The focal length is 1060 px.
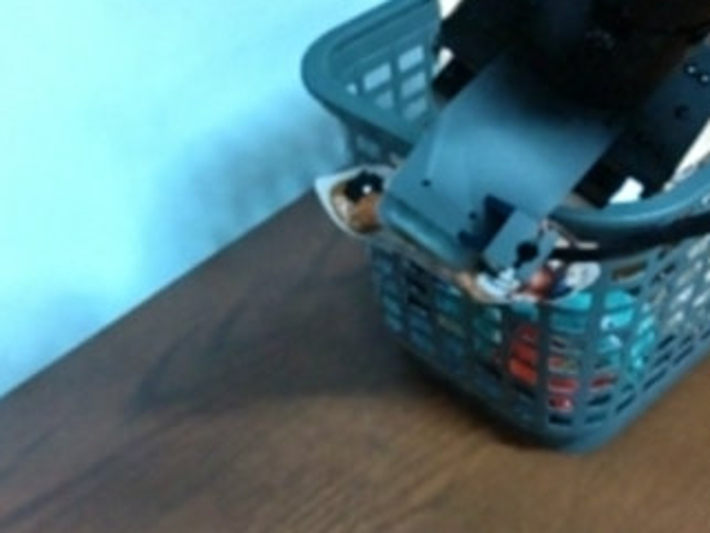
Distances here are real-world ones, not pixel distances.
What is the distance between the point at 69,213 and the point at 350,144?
0.879 ft

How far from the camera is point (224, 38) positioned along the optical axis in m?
0.934

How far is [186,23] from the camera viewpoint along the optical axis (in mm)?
894

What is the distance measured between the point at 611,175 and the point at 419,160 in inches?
3.22

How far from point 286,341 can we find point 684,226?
669mm

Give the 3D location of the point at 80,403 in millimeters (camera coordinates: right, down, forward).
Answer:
(-237, 118, 895)

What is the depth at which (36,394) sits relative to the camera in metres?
0.906

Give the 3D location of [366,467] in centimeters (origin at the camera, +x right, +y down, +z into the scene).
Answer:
(0.8, 15.8, 82.8)

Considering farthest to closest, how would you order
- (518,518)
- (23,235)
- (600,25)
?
(23,235) > (518,518) > (600,25)

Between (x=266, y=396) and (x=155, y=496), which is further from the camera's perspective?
(x=266, y=396)

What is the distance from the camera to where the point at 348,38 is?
2.573 feet

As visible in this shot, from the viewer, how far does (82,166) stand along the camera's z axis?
0.872 m

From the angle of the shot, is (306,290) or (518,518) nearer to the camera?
(518,518)

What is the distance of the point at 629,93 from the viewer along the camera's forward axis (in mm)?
384

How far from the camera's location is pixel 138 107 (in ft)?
2.923

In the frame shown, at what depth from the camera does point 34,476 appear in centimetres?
83.5

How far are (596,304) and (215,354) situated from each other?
37.6 cm
